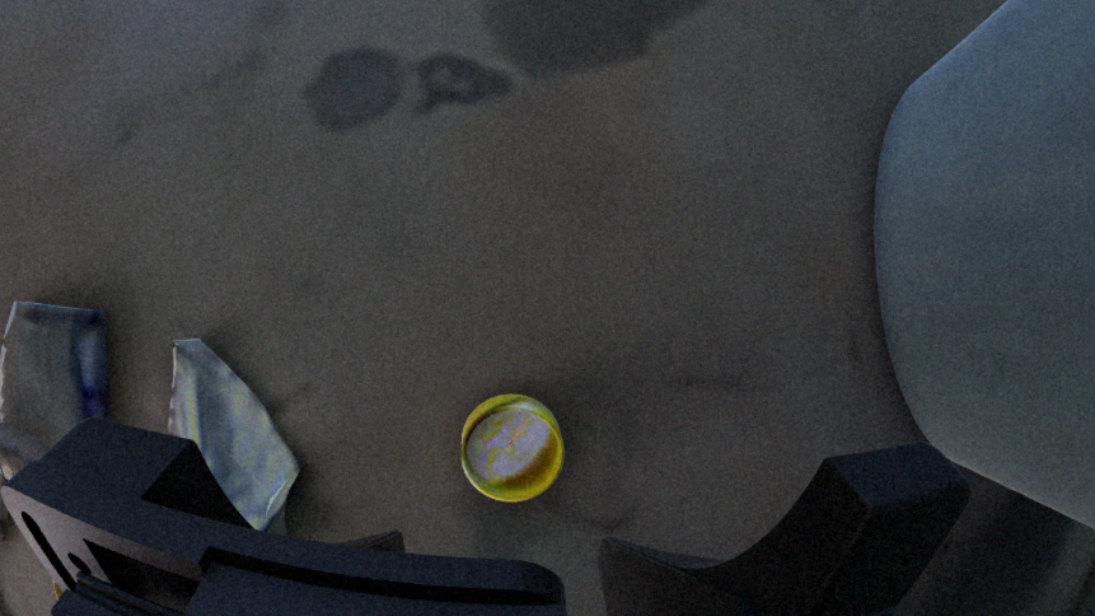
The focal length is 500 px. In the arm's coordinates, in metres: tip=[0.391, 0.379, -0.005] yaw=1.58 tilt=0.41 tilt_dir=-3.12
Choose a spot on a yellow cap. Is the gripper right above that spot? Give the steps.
Yellow cap: at (518, 469)
Where the gripper would land: (502, 498)
Error right in the image ≈ 0.005 m
Error up in the image ≈ 0.014 m
Image right, in the arm's axes = (cos(yaw), sin(yaw)) = (cos(1.58), sin(1.58)) = (-0.009, 1.000)
Image up, in the arm's axes = (-sin(yaw), cos(yaw)) = (-1.000, -0.009)
Move = error right × image right + error up × image up = 0.005 × (-0.009, 1.000) + 0.014 × (-1.000, -0.009) = (-0.014, 0.005) m
New position = tip + move = (0.391, 0.379) + (-0.014, 0.005) = (0.377, 0.384) m
Length of the move = √((-0.014)² + 0.005²) = 0.015 m
Lined up (within 0.02 m)? 0.015 < 0.02, so yes
